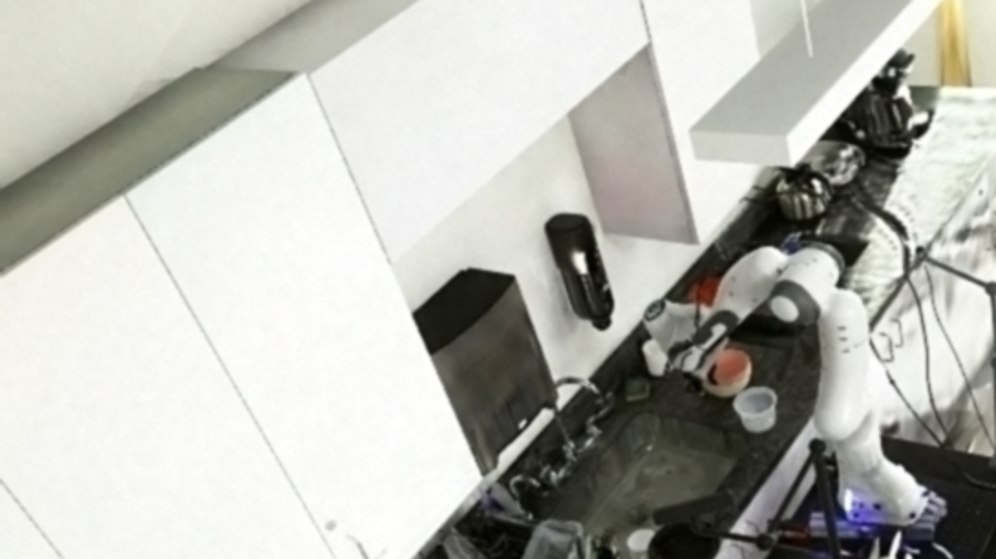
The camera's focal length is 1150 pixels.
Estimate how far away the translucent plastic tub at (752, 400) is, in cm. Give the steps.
Actual size ≈ 12.8 cm
Edges: (749, 389), (769, 429)
Size in pixels = √((769 - 749)² + (429 - 389)²) = 45 px
Depth = focal length · actual size / size in pixels = 1150 · 12.8 / 45 = 327.1 cm
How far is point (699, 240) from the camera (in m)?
3.090
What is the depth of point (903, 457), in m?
3.101
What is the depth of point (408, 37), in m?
2.154
